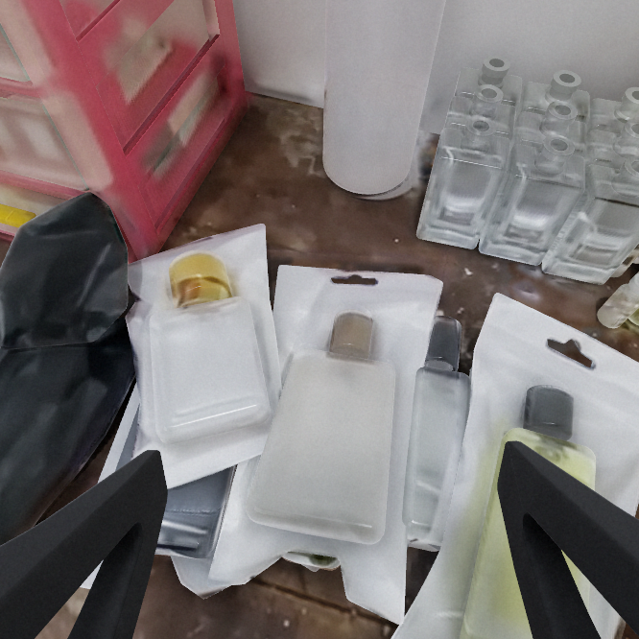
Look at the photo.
Relative to the camera, the bagged clear bottle at column 207, row 390 sits at a depth of 0.200 m.
The estimated distance from the square glass bottle at column 591, row 236 to the bagged frosted bottle at column 319, row 506 is 0.189 m.
The depth of the bagged frosted bottle at column 319, row 506 is 0.182 m.
In this image, the depth of the square glass bottle at column 591, row 236 is roughly 0.251 m.
The picture puts the white plastic bottle at column 380, row 44 at a depth of 0.230 m.
Taking the spot at pixel column 64, row 627 as the reference, the spot at pixel column 135, row 107 is farther away by 0.046 m.
